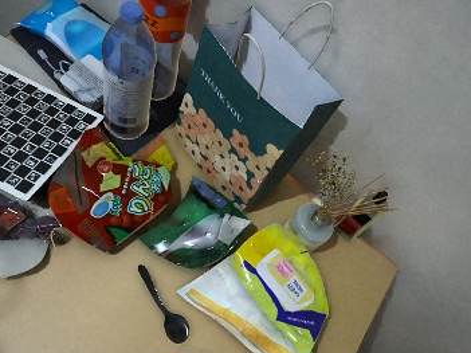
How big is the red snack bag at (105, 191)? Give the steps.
Real size ≈ 16.2 cm
Edge pixels: (63, 162), (147, 221)
Size in the image = sqrt((147 - 63)^2 + (221 - 162)^2) = 103 px
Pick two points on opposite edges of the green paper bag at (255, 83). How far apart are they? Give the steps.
Real size ≈ 23.4 cm
Edge pixels: (200, 40), (319, 134)
Size in the image = sqrt((319 - 200)^2 + (134 - 40)^2) = 152 px
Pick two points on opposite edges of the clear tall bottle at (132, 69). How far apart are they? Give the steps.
Real size ≈ 7.8 cm
Edge pixels: (103, 71), (154, 69)
Size in the image = sqrt((154 - 103)^2 + (71 - 69)^2) = 51 px
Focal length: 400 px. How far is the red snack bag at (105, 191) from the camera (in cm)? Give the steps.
Depth = focal length * real size / size in the image = 400 * 16.2 / 103 = 62.9 cm
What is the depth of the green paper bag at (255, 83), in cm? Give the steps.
Depth = focal length * real size / size in the image = 400 * 23.4 / 152 = 61.6 cm
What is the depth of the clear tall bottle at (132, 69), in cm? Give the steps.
Depth = focal length * real size / size in the image = 400 * 7.8 / 51 = 61.2 cm
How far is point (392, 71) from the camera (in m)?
0.580
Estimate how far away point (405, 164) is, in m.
0.675
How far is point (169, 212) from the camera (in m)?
0.712
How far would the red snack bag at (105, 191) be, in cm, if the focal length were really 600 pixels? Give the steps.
Depth = focal length * real size / size in the image = 600 * 16.2 / 103 = 94.4 cm
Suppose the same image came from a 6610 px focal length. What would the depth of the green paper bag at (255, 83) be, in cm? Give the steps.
Depth = focal length * real size / size in the image = 6610 * 23.4 / 152 = 1017.6 cm
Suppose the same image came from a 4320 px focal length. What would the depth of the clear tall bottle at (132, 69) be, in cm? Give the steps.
Depth = focal length * real size / size in the image = 4320 * 7.8 / 51 = 660.7 cm
